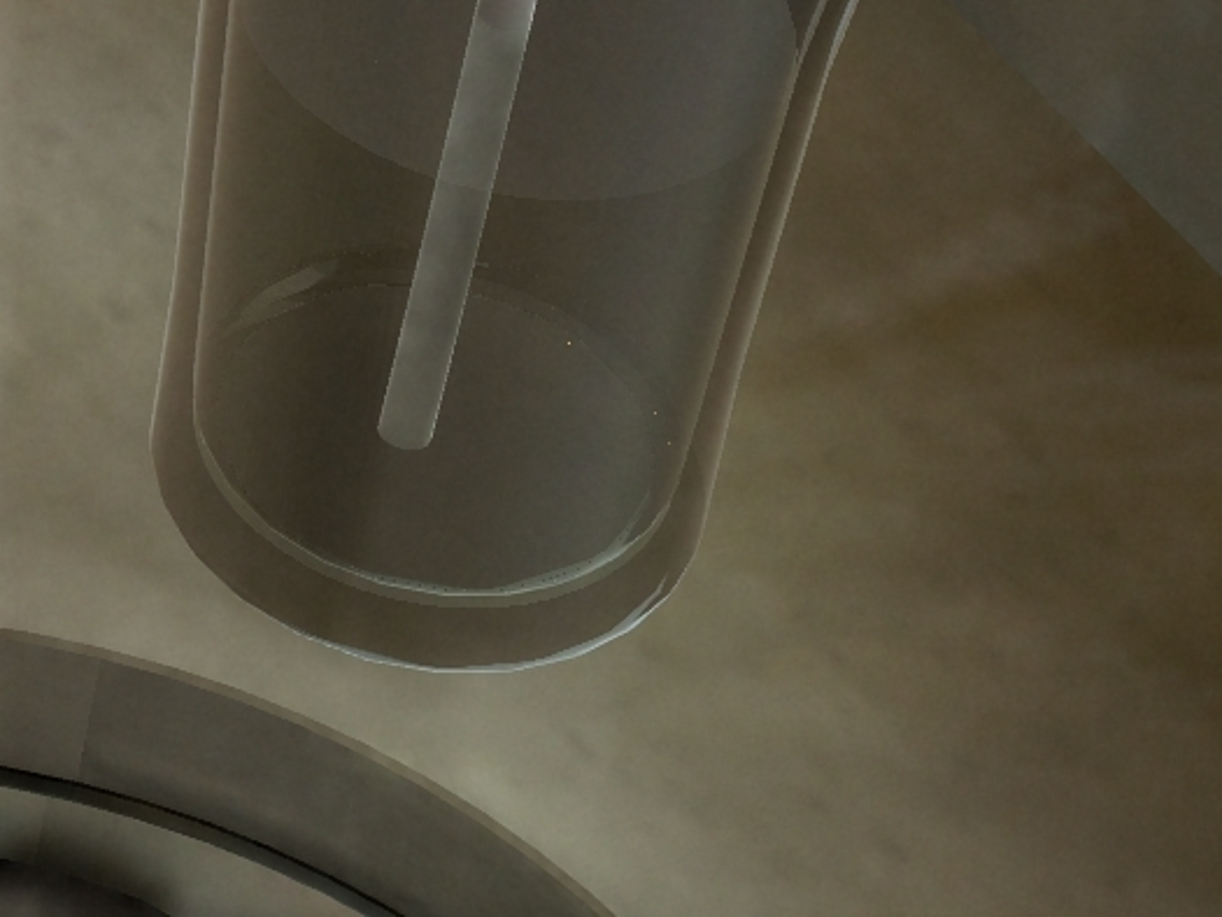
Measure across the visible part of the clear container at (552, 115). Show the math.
Physical size ≈ 6.3 cm
Endpoints: (190, 92), (812, 132)
Apparent size = √((812 − 190)² + (132 − 92)²) = 623 px
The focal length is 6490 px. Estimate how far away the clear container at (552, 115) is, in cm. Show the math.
Depth = focal length × physical size ÷ apparent size = 6490 × 6.3 ÷ 623 = 65.6 cm
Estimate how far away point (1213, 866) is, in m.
0.691
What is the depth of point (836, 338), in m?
0.742
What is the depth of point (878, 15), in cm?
78.9
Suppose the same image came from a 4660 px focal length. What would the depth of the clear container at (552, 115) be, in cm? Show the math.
Depth = focal length × physical size ÷ apparent size = 4660 × 6.3 ÷ 623 = 47.1 cm
